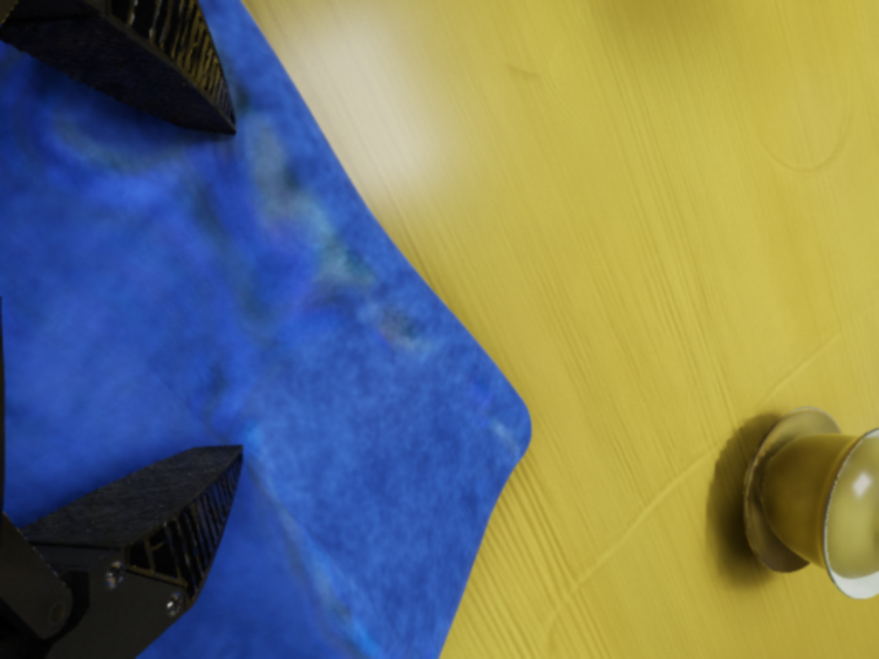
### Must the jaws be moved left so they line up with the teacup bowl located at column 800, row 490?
nope

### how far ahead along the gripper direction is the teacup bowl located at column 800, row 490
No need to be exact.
14 cm more.

